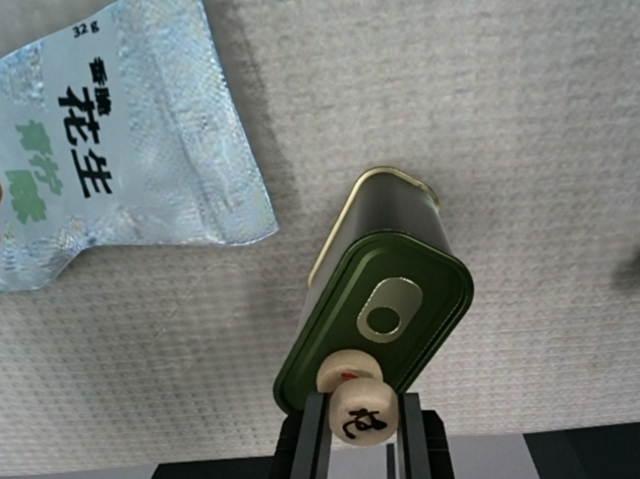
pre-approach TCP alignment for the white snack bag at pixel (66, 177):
left by 0.128 metres, up by 0.063 metres
